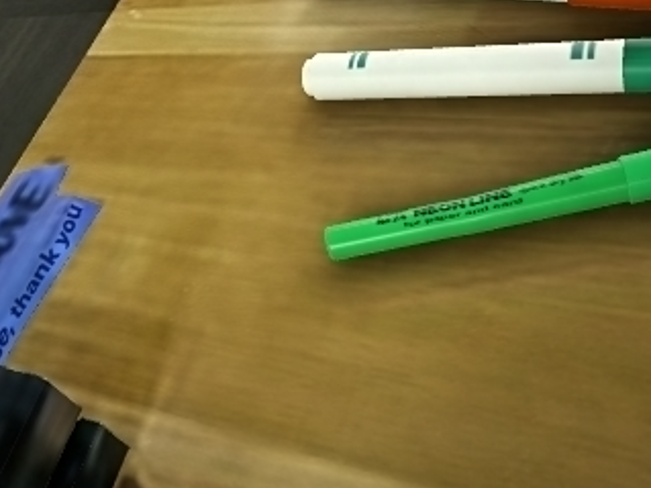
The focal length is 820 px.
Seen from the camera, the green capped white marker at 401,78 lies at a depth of 10 inches.
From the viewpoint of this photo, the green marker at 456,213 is 8 inches away.
